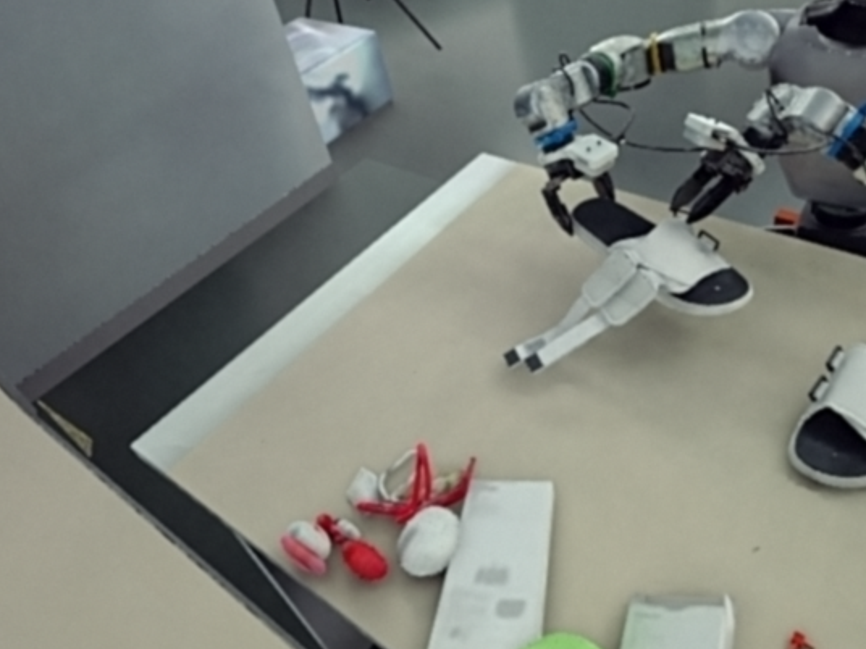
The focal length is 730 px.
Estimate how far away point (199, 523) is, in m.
1.788
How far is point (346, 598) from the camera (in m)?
0.769
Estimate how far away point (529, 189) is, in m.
1.276
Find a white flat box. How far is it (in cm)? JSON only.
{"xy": [480, 627], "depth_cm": 70.3}
